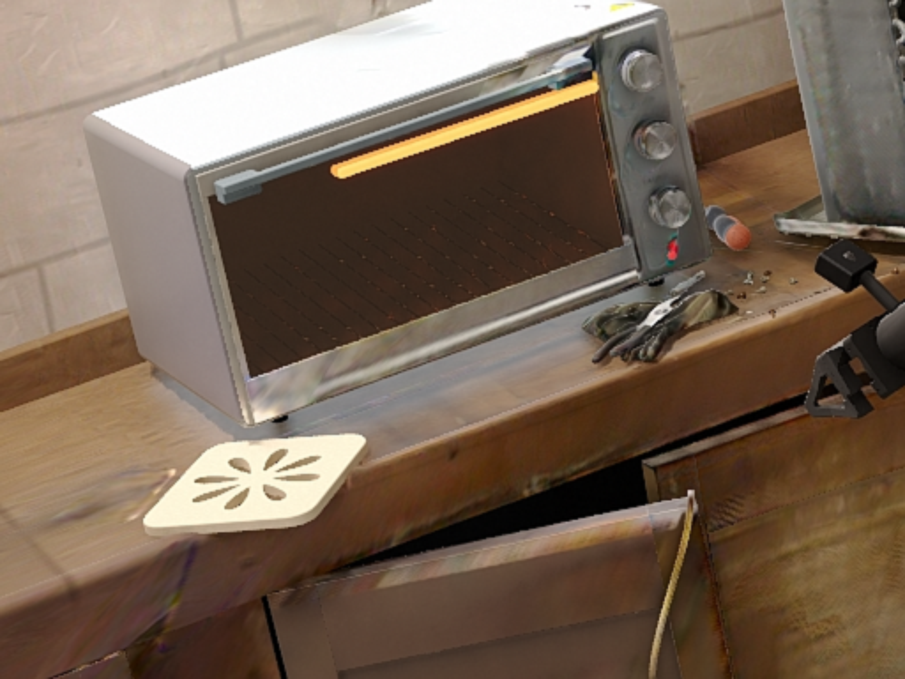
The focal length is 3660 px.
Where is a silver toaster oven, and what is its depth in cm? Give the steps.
Position in the image: (297, 156)
Edges: (122, 288), (681, 104)
Span in the image = sqrt((681 - 122)^2 + (288 - 104)^2) = 589 px
Physical span: about 62.5 cm
Distance = focal length * physical span / span in the image = 3660 * 62.5 / 589 = 388.4 cm
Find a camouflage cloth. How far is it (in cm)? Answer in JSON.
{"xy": [709, 305], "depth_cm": 380.9}
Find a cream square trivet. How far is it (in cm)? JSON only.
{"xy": [207, 490], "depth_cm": 362.9}
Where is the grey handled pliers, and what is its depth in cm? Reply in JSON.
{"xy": [661, 312], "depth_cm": 381.4}
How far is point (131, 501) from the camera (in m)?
3.67
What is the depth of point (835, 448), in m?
3.83
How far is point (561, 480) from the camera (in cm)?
370.8
